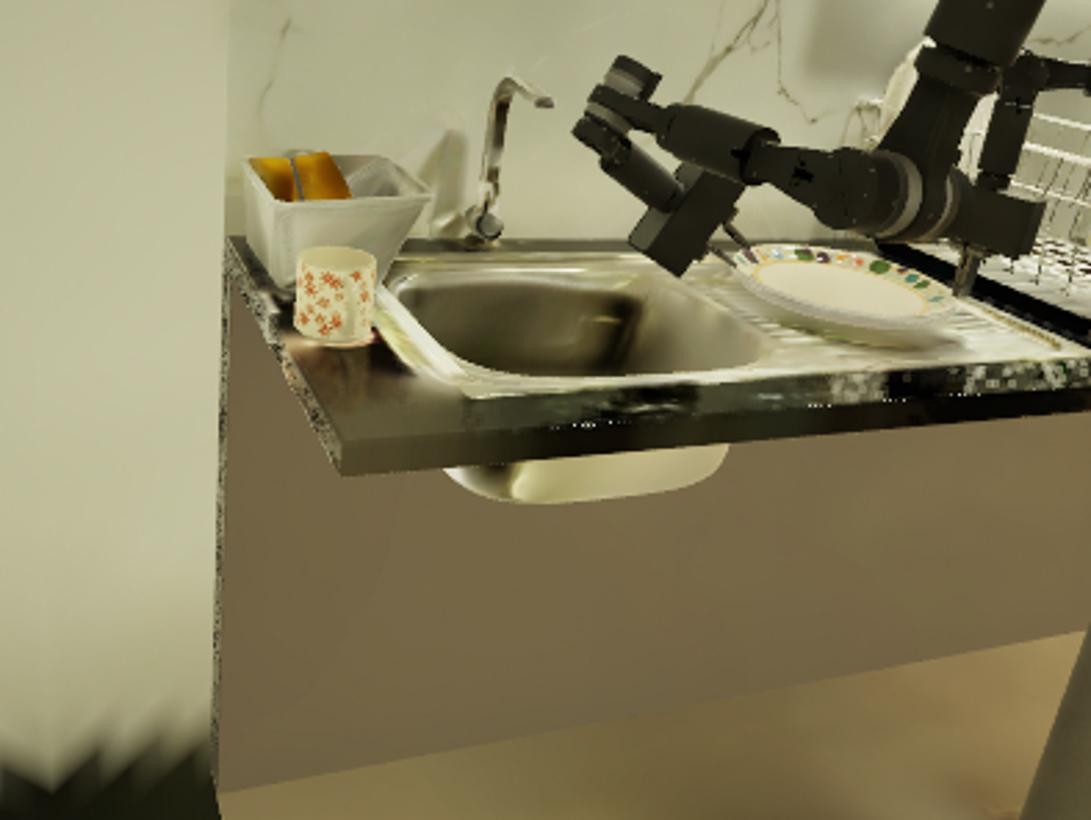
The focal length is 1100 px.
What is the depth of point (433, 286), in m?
1.432
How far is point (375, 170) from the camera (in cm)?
141.1
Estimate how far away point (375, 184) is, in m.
1.409
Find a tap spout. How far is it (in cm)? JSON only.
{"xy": [544, 101], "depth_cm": 131.8}
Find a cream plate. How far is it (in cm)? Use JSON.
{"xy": [776, 272], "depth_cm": 155.9}
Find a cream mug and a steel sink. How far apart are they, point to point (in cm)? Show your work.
Cream mug: pixel (325, 300), depth: about 110.9 cm
Steel sink: pixel (474, 322), depth: about 148.1 cm
Difference in the image plane: about 13.9 cm
Depth difference = 148.1 - 110.9 = 37.2 cm
Total distance = sqrt(difference in the image plane^2 + depth difference^2) = sqrt(13.9^2 + 37.2^2) = 39.7 cm
